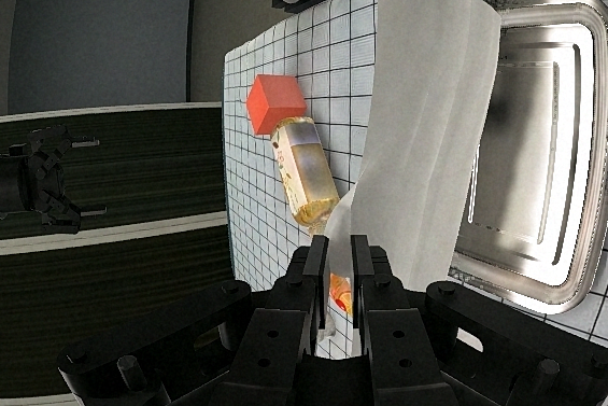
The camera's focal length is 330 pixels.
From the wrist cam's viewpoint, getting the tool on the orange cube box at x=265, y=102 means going up.
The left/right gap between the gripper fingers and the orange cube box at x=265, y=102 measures 11.7 centimetres to the left.
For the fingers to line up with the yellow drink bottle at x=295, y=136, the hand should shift 6.6 centimetres to the left.
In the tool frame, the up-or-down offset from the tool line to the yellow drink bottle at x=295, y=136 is 2.1 centimetres up.
